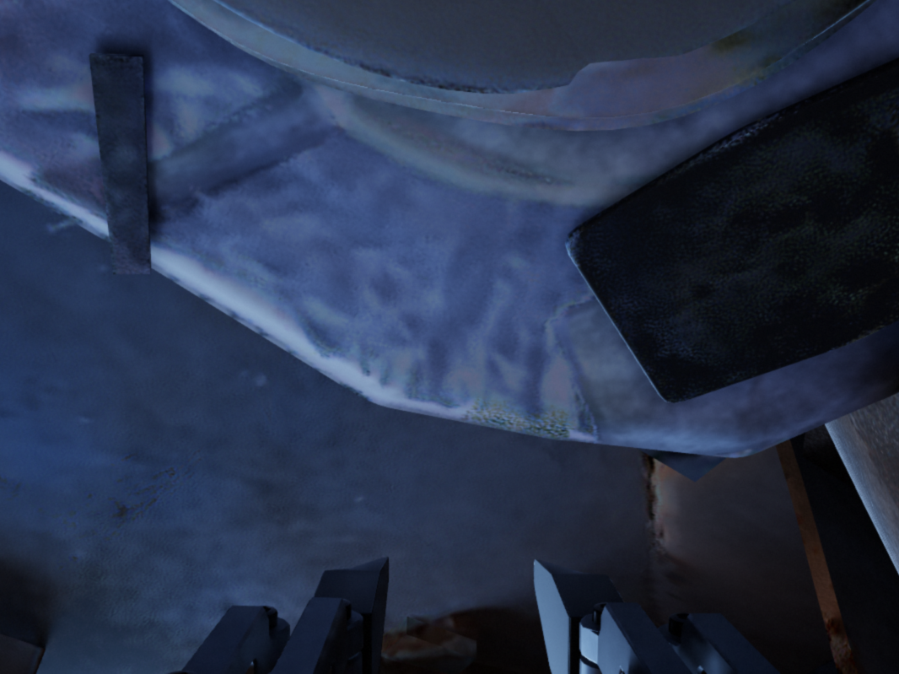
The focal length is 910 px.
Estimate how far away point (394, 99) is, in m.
0.335
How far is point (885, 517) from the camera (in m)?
0.515
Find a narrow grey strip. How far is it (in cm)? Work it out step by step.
Position in the image: (126, 241)
Edges: (101, 164), (147, 162)
Apparent size = √((147 − 101)² + (164 − 162)²) = 46 px
Actual size ≈ 1.9 cm
Distance = focal length × actual size / apparent size = 910 × 1.9 / 46 = 37.6 cm
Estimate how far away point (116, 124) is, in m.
0.350
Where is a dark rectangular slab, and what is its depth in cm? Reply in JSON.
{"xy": [848, 246], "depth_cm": 37.5}
